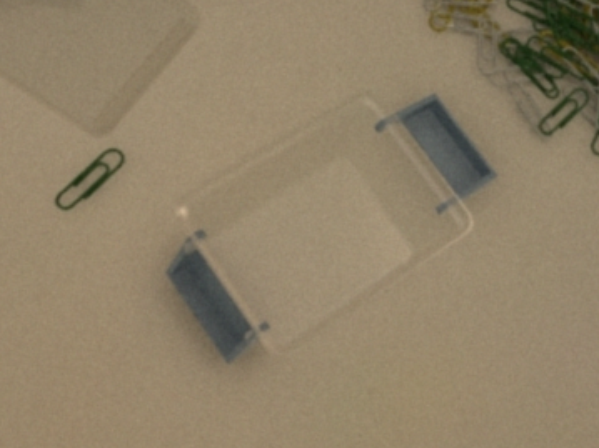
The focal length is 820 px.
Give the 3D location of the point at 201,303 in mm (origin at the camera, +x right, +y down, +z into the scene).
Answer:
(-32, 26, 272)

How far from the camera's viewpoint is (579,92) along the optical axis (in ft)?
1.076

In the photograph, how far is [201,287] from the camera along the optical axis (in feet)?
0.896

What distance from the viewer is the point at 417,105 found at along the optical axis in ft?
0.917

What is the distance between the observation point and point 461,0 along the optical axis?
332mm

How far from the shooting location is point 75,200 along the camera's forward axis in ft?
0.946

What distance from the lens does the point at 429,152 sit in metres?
0.282

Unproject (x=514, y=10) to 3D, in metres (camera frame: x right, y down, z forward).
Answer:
(0.090, -0.089, 0.336)

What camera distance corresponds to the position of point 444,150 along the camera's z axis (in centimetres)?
28.4

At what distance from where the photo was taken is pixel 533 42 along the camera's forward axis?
0.331 meters

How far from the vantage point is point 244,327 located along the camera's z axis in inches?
10.39
